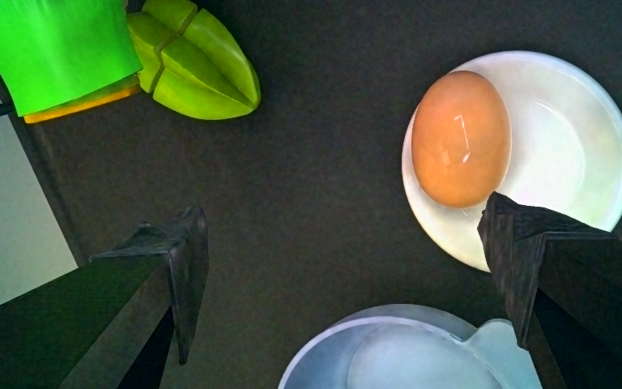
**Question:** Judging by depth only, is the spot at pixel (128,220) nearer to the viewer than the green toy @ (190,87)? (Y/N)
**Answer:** N.

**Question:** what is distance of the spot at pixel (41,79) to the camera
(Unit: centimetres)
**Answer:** ~13.9 cm.

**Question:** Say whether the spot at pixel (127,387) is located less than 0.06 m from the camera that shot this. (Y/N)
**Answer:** N.

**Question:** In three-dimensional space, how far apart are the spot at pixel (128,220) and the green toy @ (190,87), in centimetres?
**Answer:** ~10.7 cm.

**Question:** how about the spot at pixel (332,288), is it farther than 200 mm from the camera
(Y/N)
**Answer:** Y.

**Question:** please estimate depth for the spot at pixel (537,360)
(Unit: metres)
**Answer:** ~0.130 m.

